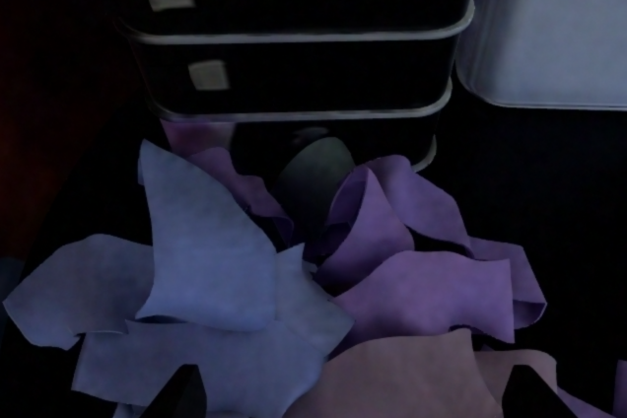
> am I lined up on the surface at x=341, y=206 to within 4 centimetres
a: No
b: Yes
a
> how far till the fingertips are even with the blue band seen at x=228, y=261
a: 11 centimetres
b: 6 centimetres
a
> If I wanted my jaws lined up with the blue band seen at x=228, y=261, how far would I slide sideways?
a: left by 5 centimetres
b: right by 5 centimetres
a
